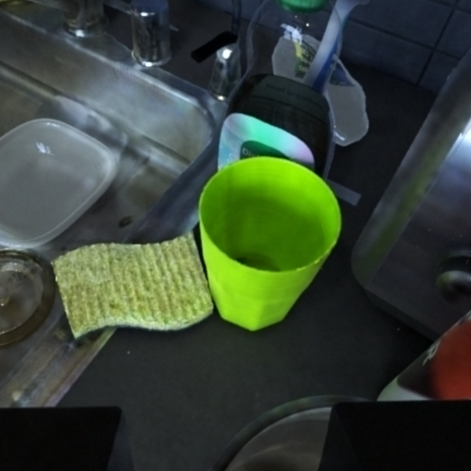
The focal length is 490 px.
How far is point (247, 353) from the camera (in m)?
0.360
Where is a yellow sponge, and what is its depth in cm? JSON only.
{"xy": [148, 276], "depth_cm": 37.4}
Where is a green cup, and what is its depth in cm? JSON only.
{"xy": [253, 214], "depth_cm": 36.3}
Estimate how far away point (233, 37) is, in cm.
46.9
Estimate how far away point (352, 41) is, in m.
0.541
